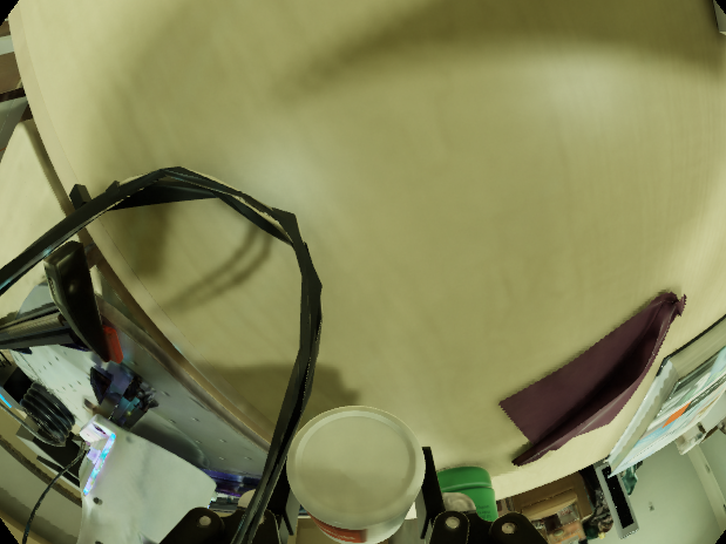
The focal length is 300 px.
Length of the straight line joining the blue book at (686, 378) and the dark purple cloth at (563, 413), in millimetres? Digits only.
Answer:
114
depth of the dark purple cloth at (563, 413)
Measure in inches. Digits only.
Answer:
7.0
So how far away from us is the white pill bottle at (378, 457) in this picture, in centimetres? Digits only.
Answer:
9.5
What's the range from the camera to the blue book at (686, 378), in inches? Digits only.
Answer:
5.1
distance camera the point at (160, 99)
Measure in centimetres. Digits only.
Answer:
8.0
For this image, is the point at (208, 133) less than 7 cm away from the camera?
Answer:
No.
